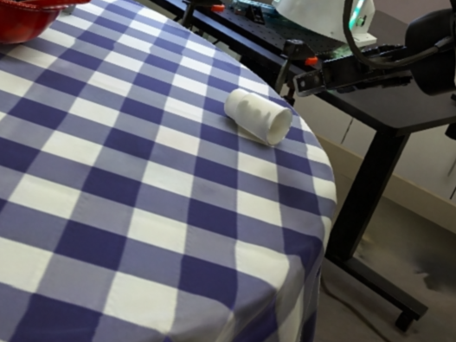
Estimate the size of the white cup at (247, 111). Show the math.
Real size: about 7.6 cm
Edge pixels: (225, 100), (287, 131)
Size in pixels = sqrt((287 - 225)^2 + (131 - 100)^2) = 69 px
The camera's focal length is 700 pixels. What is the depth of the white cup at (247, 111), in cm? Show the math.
Depth = focal length * real size / size in pixels = 700 * 7.6 / 69 = 77.1 cm
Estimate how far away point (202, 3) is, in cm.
113.6
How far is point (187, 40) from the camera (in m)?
1.011
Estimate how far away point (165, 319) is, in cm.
41.7
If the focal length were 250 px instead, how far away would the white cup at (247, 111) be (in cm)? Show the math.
Depth = focal length * real size / size in pixels = 250 * 7.6 / 69 = 27.5 cm
